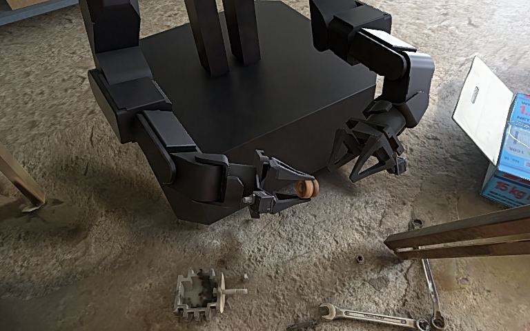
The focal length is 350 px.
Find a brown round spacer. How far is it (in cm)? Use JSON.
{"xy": [312, 191], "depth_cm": 58.1}
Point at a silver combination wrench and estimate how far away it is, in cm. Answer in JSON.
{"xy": [352, 314], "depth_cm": 72.1}
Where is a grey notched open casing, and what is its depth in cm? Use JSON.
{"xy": [199, 289], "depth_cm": 77.7}
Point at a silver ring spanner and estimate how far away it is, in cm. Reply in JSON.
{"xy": [425, 265], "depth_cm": 76.7}
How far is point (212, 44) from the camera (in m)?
0.847
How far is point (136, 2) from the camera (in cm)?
61.5
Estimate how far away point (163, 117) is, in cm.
63.9
